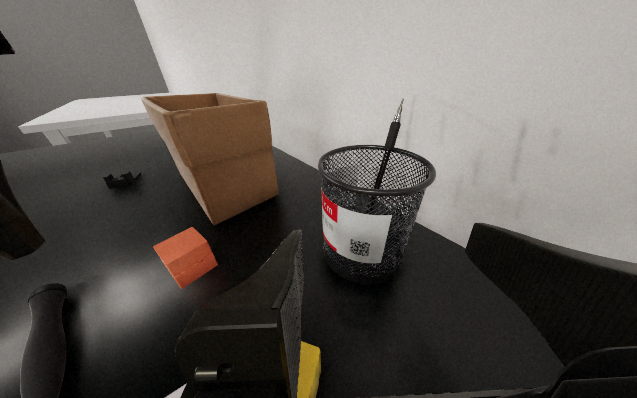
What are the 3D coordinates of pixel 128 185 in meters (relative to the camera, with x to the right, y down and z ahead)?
(-0.331, -0.023, 0.350)

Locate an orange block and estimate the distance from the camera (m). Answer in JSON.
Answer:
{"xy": [196, 258], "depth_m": 0.184}

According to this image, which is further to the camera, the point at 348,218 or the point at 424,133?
the point at 424,133

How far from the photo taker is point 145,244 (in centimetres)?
23.0

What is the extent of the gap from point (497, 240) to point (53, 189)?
603mm

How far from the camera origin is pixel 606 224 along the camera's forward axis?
153 mm

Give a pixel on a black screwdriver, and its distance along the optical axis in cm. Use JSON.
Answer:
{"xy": [37, 376], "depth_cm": 11.9}

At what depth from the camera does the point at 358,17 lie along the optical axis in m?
0.248

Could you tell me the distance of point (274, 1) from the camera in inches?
14.15

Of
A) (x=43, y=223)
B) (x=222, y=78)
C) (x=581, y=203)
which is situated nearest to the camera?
(x=581, y=203)

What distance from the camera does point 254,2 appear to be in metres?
0.407

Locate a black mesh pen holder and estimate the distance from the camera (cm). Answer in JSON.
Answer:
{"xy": [362, 252], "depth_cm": 15.8}

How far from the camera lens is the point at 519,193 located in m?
0.187

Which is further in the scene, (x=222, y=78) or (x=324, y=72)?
(x=222, y=78)

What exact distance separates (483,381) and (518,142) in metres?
0.185

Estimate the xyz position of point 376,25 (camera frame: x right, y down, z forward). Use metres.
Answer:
(0.068, -0.203, 0.234)

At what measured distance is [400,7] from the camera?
0.209 m

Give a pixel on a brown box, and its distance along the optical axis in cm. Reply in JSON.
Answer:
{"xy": [238, 148], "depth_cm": 23.1}

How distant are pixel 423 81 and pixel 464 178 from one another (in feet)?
0.377

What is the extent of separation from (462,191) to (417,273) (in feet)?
0.360

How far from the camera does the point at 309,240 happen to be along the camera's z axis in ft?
0.752
